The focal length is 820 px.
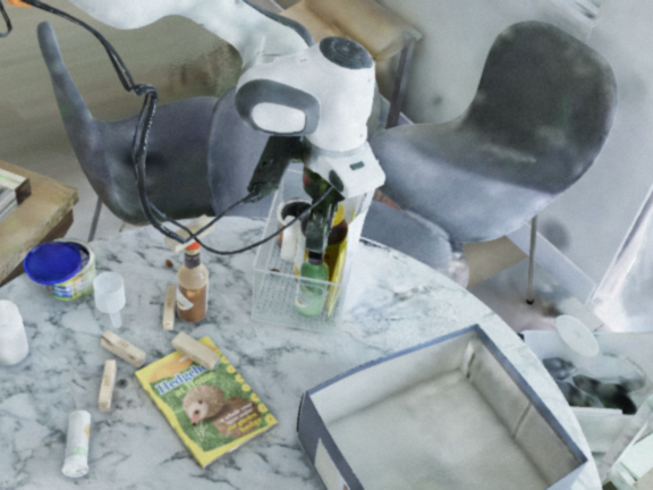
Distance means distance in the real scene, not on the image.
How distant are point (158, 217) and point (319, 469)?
0.931 m

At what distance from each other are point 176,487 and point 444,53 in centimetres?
186.2

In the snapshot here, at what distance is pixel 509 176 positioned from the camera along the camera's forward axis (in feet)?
7.132

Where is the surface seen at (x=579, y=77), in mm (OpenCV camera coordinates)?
(636, -420, 2034)

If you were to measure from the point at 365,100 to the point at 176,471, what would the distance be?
1.889 ft

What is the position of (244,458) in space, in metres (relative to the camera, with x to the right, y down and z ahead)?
(-0.118, 0.307, 1.180)

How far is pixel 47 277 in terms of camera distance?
4.240 feet

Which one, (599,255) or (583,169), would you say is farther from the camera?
(599,255)

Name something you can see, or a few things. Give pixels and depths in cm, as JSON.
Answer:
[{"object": "small white tube", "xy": [76, 442], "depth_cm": 113.5}, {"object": "chair", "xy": [468, 176], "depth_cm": 215.7}, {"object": "wooden block", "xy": [209, 363], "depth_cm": 126.0}]

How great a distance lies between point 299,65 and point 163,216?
0.262 metres

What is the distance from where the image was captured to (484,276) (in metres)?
2.538

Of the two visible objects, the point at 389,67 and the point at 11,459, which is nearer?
the point at 11,459

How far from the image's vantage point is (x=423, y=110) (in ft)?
9.247

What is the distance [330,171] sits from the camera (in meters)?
1.092

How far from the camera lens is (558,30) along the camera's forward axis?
6.780ft

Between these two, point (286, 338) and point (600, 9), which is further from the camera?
point (600, 9)

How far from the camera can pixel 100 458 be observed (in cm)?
115.5

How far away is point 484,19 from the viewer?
2431mm
